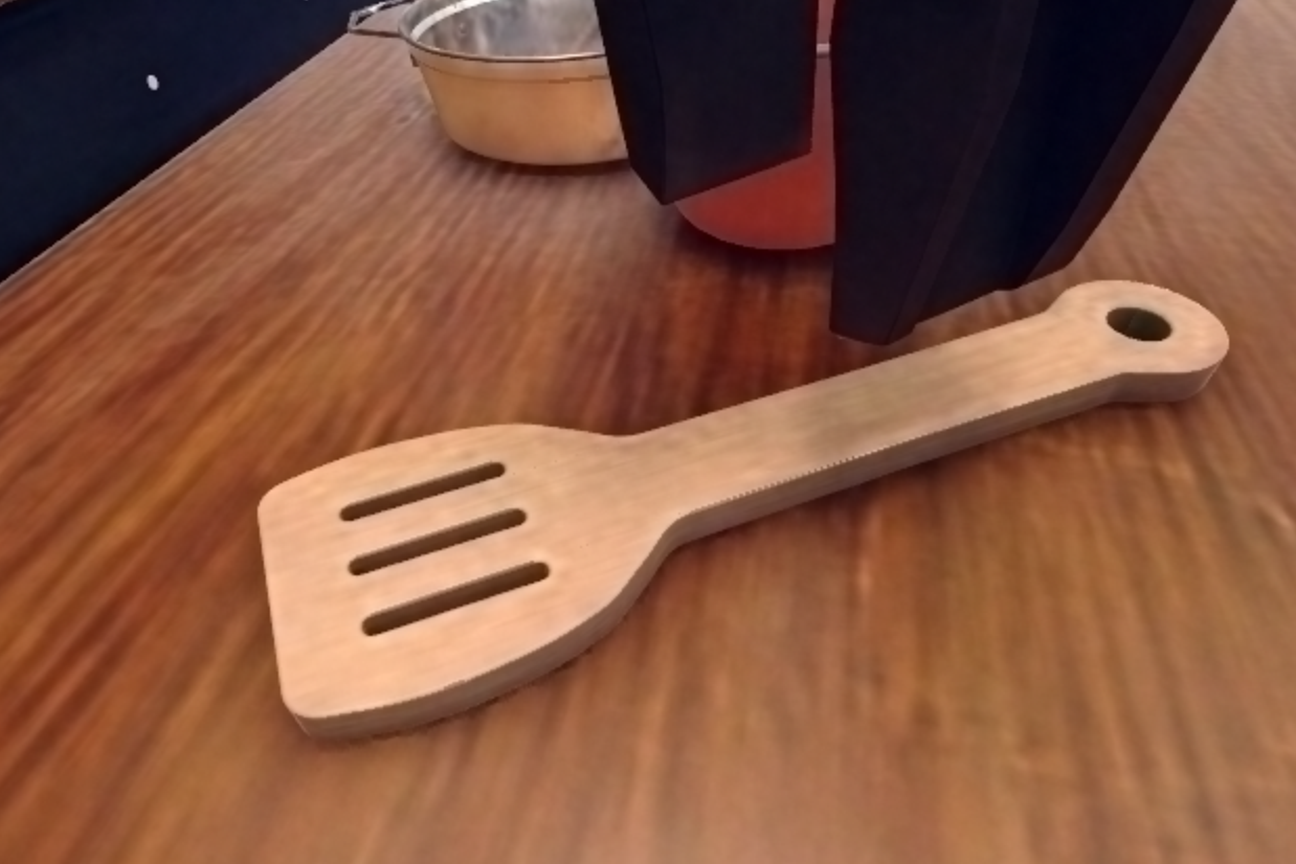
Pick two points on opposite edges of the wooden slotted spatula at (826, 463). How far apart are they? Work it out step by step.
Physical size ~ 14.6 cm
Opposite edges: (272, 622), (1228, 349)
Size in pixels = sqrt((1228 - 272)**2 + (622 - 349)**2) = 994 px
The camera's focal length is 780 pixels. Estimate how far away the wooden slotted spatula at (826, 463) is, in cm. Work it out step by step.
Depth = focal length * physical size / size in pixels = 780 * 14.6 / 994 = 11.5 cm
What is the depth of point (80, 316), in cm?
17.4
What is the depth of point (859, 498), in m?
0.116
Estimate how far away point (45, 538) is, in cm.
12.4
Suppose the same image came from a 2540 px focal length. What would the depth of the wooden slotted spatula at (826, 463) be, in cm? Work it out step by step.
Depth = focal length * physical size / size in pixels = 2540 * 14.6 / 994 = 37.3 cm
